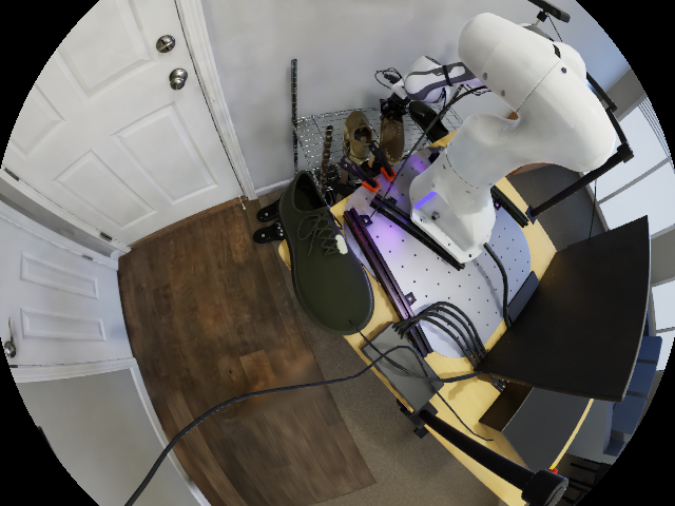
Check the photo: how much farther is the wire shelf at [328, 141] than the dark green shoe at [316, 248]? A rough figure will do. 19 centimetres.
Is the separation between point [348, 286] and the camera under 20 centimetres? No.
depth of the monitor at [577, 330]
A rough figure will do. 26 centimetres.
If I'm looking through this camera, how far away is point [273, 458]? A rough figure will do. 100 centimetres.
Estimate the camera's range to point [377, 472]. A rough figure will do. 102 centimetres.
